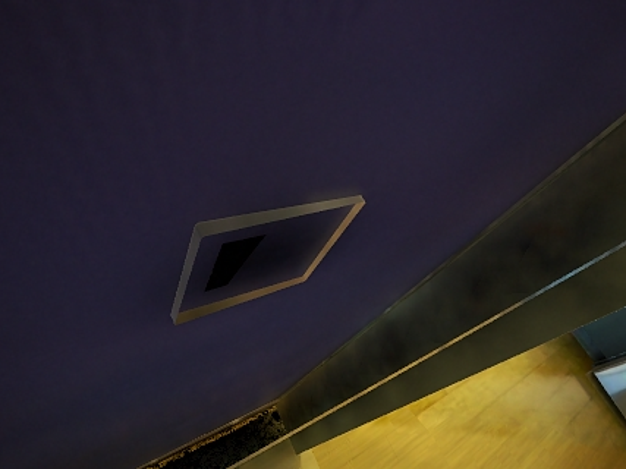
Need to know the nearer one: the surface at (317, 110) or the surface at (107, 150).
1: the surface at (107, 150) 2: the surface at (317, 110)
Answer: 1
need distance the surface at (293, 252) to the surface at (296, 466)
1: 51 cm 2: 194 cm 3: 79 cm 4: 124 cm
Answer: 4
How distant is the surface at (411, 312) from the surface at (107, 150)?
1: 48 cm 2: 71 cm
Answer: 2
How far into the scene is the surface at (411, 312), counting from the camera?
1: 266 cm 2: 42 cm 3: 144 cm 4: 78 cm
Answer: 4
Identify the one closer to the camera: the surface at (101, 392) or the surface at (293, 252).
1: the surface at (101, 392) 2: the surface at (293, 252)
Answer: 2
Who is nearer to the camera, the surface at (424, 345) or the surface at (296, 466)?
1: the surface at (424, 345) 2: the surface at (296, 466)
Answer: 1
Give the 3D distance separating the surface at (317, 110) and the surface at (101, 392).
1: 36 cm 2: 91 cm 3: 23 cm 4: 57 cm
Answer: 1
